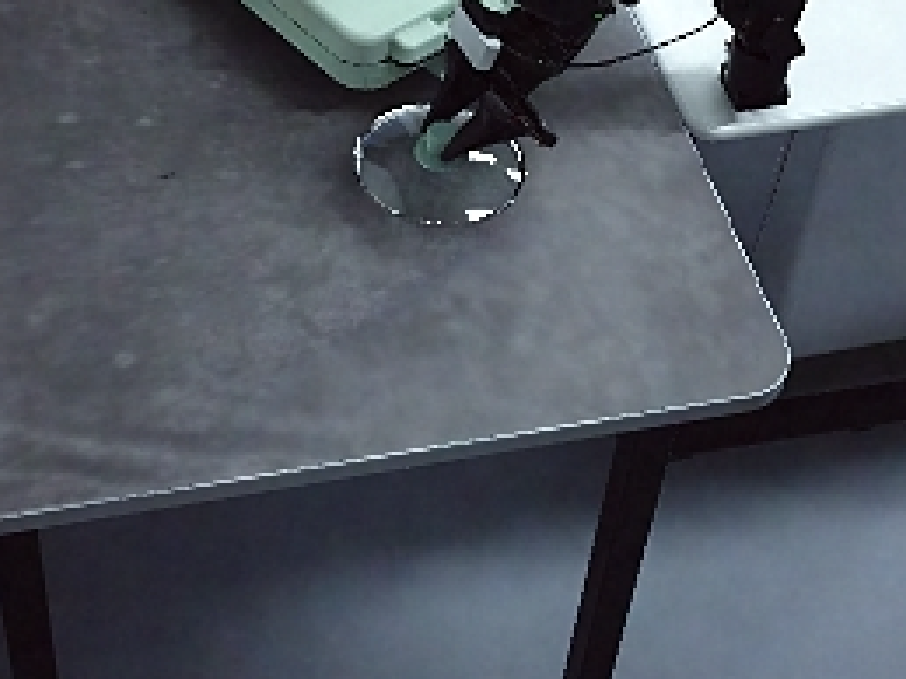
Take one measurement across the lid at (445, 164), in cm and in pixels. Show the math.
True size ≈ 15.6 cm
Edges: (354, 164), (523, 164)
Apparent size = 523 - 354 = 169 px
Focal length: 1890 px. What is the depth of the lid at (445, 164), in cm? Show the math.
Distance from the camera = focal length · true size / apparent size = 1890 · 15.6 / 169 = 174.5 cm
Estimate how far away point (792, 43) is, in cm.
179.5
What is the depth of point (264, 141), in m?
1.762
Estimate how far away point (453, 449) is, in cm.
154.5
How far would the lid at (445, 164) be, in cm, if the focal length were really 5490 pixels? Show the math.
Distance from the camera = focal length · true size / apparent size = 5490 · 15.6 / 169 = 506.8 cm
